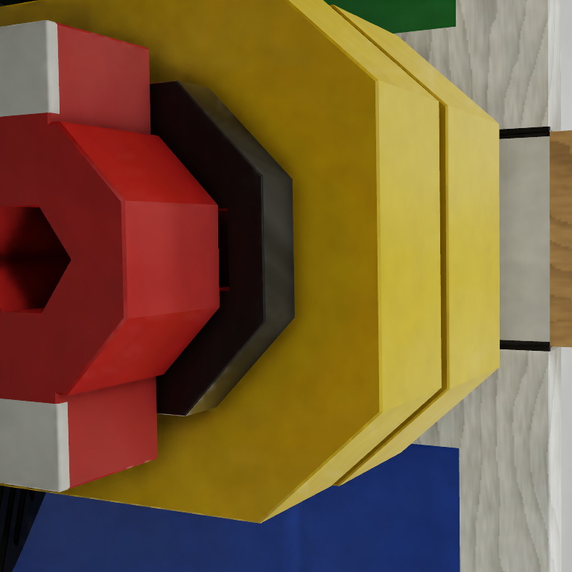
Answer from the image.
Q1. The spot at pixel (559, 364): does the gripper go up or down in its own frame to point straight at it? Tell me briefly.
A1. Move down.

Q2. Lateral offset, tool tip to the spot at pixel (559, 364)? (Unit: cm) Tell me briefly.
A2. From here, 11.4 cm to the right.

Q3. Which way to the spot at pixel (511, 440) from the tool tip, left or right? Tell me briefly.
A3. Right, judging by the image.

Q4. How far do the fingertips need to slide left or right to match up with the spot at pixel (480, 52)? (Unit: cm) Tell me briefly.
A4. 9.7 cm to the right or so.

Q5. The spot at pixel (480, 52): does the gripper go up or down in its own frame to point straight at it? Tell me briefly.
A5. The gripper should go up.

